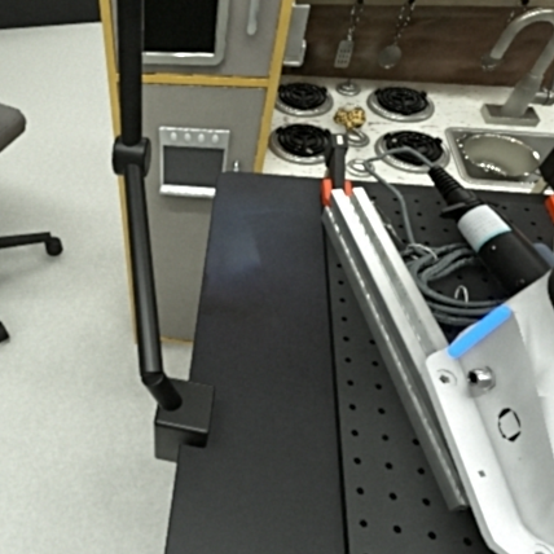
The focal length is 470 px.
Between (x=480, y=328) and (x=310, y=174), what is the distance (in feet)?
1.86

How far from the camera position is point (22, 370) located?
1.13m

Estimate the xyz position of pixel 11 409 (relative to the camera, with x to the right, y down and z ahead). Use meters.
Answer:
(-0.704, 0.353, 1.051)

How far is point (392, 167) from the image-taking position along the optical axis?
0.98m

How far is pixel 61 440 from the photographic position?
103.4 centimetres

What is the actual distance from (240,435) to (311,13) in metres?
0.94

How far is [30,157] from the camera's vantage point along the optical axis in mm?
1728

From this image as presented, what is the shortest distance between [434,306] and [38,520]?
0.94m

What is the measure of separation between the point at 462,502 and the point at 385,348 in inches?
5.73

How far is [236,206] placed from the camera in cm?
64.0

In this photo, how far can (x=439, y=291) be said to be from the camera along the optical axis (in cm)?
58.2

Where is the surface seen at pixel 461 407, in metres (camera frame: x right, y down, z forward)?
(0.130, 0.107, 0.421)

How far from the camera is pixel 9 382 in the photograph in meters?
1.10

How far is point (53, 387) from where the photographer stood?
44.07 inches

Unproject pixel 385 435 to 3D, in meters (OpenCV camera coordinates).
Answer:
(0.082, 0.145, 0.451)

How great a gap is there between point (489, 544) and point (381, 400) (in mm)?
139

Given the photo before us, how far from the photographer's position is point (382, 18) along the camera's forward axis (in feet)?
3.61
